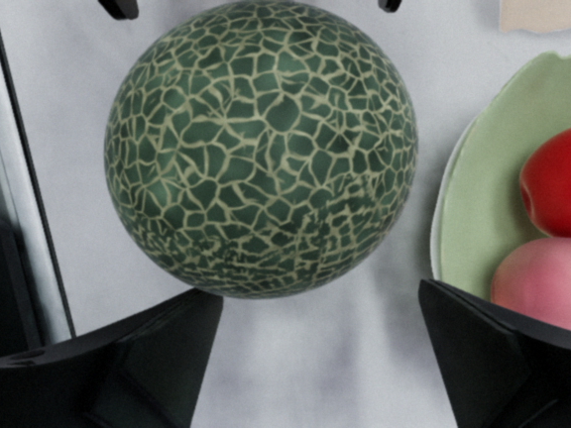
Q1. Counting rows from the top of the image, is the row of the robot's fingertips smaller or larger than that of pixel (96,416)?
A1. smaller

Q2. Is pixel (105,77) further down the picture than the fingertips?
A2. no

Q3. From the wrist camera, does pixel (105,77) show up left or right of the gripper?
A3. left

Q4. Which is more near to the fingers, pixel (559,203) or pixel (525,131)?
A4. pixel (559,203)

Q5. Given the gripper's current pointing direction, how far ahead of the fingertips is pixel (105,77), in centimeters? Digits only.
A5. 10.0

